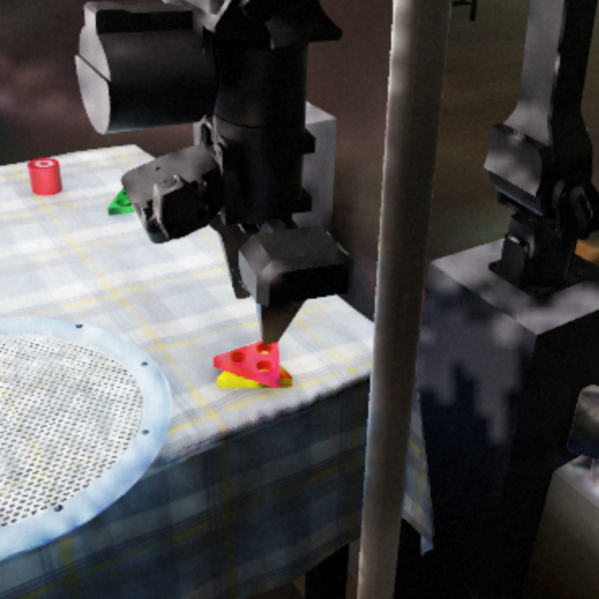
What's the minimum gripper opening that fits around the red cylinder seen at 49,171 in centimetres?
about 3.0 cm

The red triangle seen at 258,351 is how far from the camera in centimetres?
about 59.6 cm

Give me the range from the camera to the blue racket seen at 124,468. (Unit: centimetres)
about 47.7 cm

